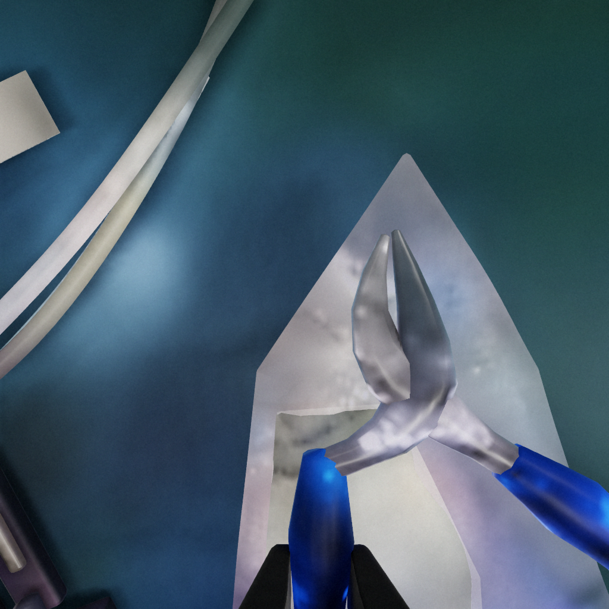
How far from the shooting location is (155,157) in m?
0.09

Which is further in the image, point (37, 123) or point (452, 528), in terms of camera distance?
point (452, 528)

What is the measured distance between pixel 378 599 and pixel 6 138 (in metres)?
0.10

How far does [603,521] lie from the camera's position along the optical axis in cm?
7.9

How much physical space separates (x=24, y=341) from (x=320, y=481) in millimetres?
60

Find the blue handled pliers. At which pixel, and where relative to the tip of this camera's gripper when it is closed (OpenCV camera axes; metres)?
[415,379], offset (0.015, -0.037, -0.012)

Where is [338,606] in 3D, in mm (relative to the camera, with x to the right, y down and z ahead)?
(6, 52, 84)

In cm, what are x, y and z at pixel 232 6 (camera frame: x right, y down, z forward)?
(-1.3, -5.3, 8.7)

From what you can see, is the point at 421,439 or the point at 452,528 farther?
the point at 452,528

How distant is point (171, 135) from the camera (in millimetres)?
88

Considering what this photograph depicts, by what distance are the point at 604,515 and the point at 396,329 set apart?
4.4 cm

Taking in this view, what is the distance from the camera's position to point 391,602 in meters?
0.07

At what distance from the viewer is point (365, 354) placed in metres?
0.08

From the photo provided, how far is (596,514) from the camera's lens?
0.08m

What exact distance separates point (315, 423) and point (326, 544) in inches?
1.24

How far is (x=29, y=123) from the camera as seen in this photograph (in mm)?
94

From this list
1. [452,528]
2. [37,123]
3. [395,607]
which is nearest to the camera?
[395,607]

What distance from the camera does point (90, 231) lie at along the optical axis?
0.08 meters
